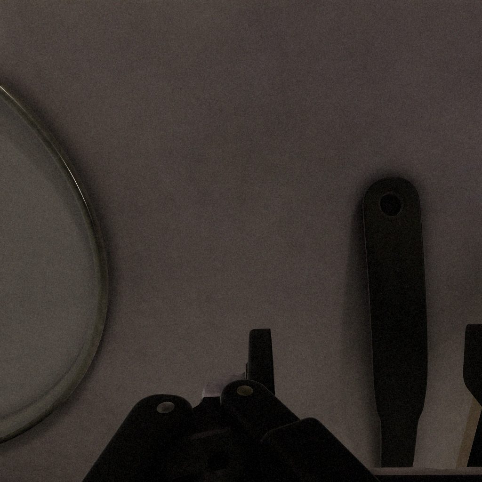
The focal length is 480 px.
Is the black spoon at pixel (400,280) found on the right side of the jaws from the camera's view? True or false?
True
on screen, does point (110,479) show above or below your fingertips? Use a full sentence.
Point (110,479) appears below the fingertips in the shot.
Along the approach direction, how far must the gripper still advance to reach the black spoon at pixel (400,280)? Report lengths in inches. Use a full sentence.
Counting only the direction the gripper points, the black spoon at pixel (400,280) is ahead of the jaw tips by 2.5 inches.
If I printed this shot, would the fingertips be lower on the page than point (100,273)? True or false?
True.
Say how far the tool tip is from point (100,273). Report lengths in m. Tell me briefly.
Measured from the fingertips, point (100,273) is 0.127 meters away.
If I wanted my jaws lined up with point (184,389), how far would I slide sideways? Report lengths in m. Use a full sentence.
The side-to-side move that centers the gripper on point (184,389) is 0.077 meters left.
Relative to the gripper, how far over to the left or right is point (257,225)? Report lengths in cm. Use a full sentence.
With respect to the gripper tips, the lateral displacement of point (257,225) is 3.7 centimeters left.
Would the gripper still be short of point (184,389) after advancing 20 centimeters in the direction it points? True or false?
False
